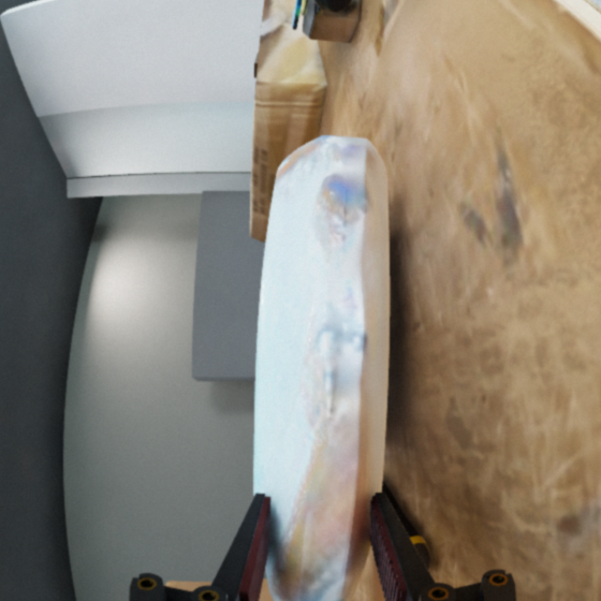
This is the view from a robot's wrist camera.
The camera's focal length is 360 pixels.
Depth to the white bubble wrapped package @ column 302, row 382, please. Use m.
0.154 m
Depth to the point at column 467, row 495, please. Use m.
0.172 m
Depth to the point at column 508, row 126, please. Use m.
0.132 m
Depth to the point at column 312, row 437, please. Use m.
0.147 m
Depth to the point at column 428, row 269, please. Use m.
0.226 m
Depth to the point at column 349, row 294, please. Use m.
0.159 m
